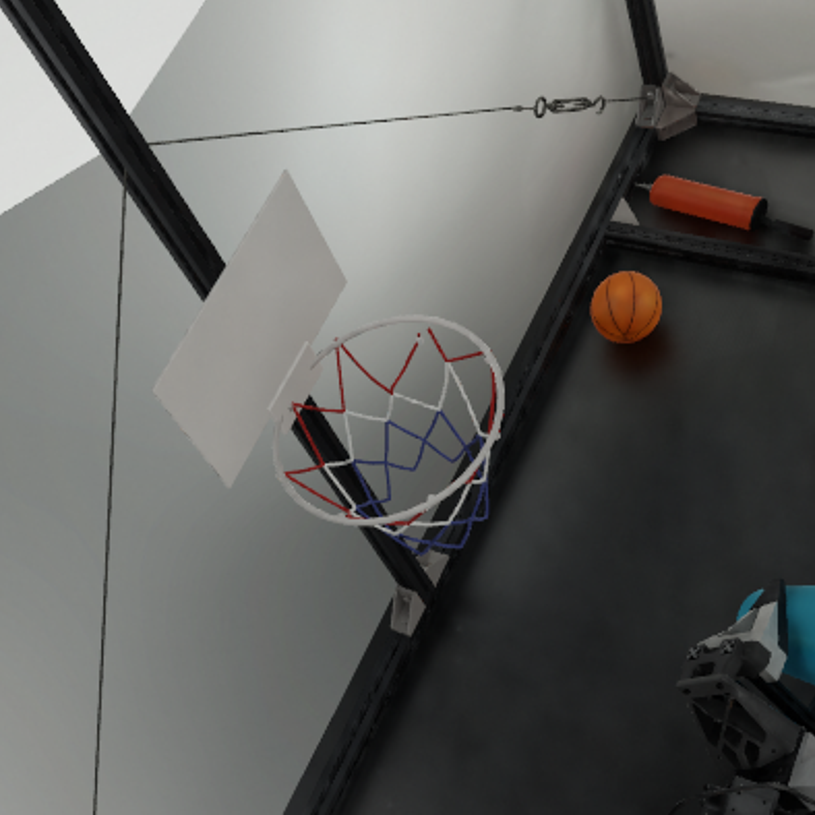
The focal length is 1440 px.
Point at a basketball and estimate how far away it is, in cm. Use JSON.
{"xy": [613, 309], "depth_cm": 133.3}
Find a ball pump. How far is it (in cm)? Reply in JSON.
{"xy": [720, 201], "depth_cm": 139.5}
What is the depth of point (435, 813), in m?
1.199
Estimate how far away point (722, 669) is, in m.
0.938
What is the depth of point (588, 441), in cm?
133.7
